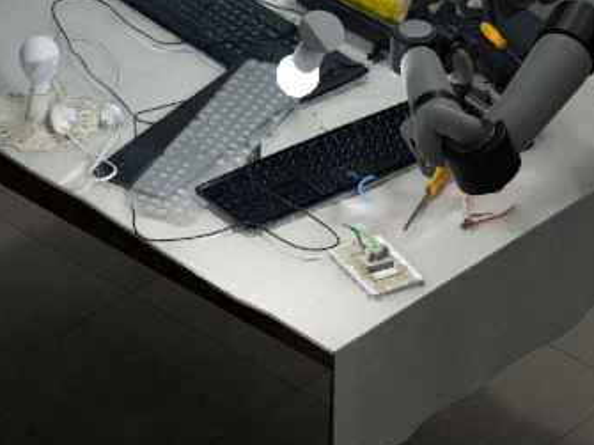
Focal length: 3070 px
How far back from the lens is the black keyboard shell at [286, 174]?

Close to 14.6 ft.

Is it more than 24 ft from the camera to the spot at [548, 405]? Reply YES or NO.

NO.

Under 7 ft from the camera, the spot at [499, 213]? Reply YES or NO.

NO.

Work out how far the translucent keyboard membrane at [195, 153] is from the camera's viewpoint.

14.7 ft from the camera.

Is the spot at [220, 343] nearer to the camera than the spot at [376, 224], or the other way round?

It looks like the spot at [376, 224] is nearer.

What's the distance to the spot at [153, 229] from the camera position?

14.3 ft.

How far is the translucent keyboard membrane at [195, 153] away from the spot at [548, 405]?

Roughly 3.5 ft.

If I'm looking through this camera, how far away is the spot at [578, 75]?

Somewhere near 12.8 ft.

